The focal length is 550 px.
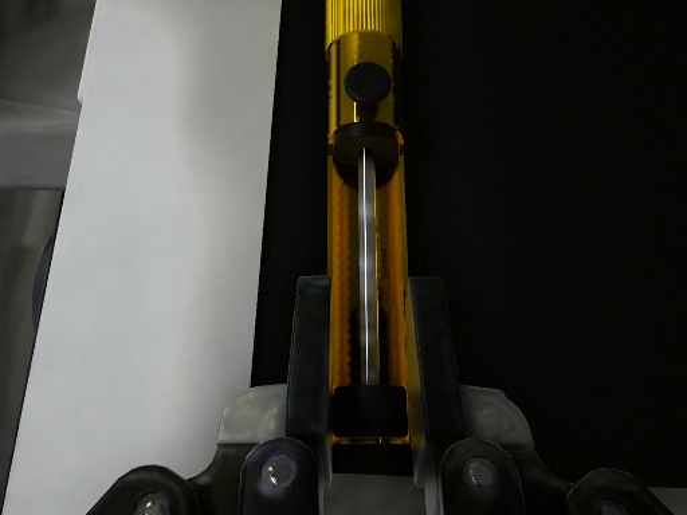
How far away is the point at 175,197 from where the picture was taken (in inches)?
5.71

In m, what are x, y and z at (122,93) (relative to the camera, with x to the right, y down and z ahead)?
(-0.062, -0.046, 0.154)

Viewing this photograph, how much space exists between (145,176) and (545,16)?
0.395 ft

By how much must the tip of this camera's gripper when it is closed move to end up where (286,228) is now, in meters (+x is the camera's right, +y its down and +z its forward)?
(-0.020, -0.018, 0.015)

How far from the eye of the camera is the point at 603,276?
0.135 meters

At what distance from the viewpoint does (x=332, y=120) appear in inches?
5.19

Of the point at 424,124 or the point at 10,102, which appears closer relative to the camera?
the point at 424,124

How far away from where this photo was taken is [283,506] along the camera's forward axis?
80 mm

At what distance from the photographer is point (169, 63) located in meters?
0.157

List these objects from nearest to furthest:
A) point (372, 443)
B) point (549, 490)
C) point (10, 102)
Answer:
1. point (549, 490)
2. point (372, 443)
3. point (10, 102)

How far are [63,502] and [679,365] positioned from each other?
14.4 centimetres

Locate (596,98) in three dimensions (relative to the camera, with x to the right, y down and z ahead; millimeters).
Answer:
(69, -43, 150)

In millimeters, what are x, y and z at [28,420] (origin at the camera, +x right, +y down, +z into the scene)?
(-74, 38, 130)

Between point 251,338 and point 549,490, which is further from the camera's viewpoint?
point 251,338

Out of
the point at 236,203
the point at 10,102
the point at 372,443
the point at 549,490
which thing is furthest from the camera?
the point at 10,102

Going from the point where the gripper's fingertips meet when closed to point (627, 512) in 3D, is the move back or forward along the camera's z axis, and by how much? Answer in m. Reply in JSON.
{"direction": "back", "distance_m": 0.044}

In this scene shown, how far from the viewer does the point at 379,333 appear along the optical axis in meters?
0.129

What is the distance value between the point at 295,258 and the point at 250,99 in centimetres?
4.8

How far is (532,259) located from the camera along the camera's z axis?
0.449ft

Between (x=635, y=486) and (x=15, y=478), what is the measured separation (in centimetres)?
12.7

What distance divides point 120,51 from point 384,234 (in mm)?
94

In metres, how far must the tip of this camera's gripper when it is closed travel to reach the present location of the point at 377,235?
0.020

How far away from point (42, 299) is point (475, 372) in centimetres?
29.0

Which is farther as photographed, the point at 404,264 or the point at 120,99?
the point at 120,99

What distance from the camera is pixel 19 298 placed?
1177mm

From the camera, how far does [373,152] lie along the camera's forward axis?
0.135m

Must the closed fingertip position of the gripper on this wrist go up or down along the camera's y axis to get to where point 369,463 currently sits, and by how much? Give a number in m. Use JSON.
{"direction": "down", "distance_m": 0.035}
